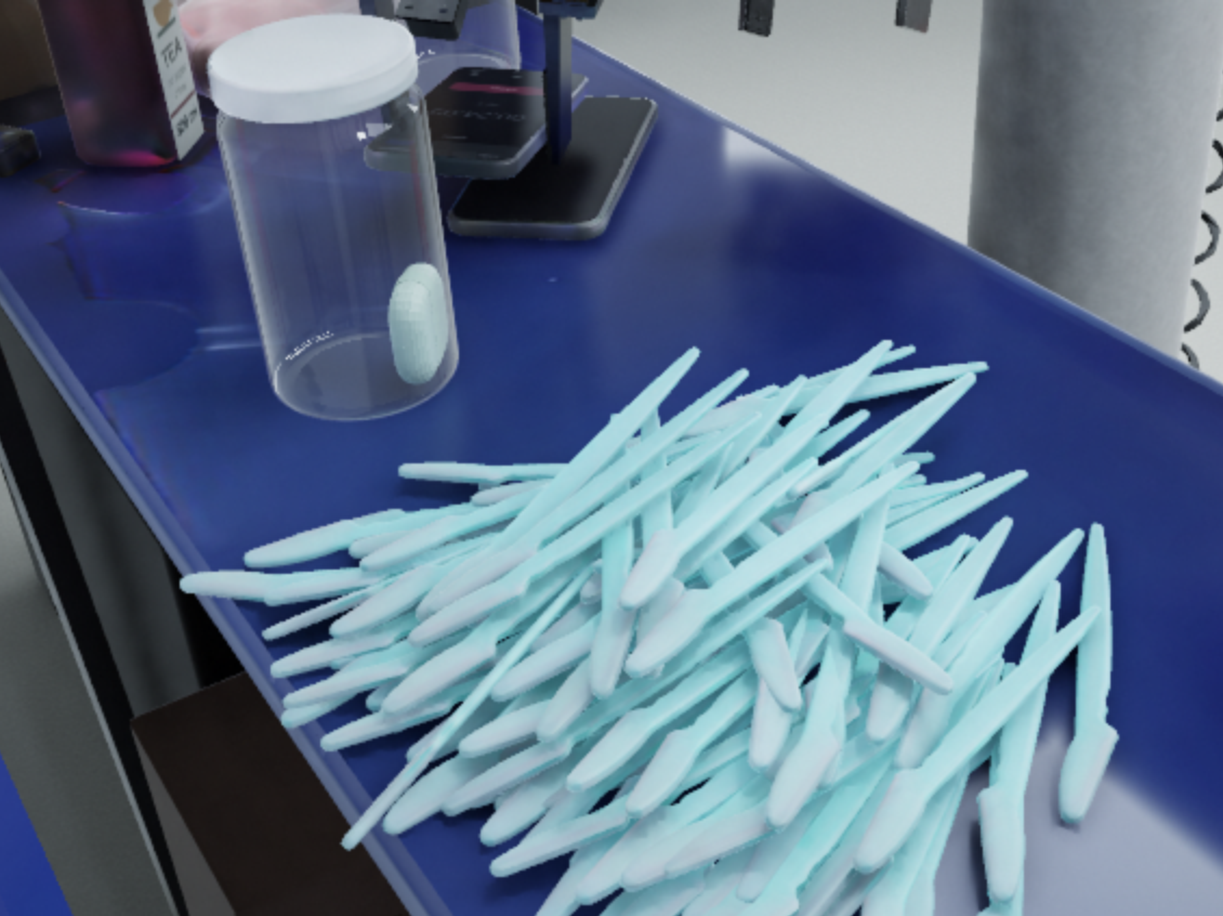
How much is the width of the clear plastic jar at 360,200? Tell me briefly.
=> The clear plastic jar at 360,200 is roughly 8.1 cm across.
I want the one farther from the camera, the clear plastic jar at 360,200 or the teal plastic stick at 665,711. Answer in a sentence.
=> Seen from the camera, of the clear plastic jar at 360,200 and the teal plastic stick at 665,711 the further one is the clear plastic jar.
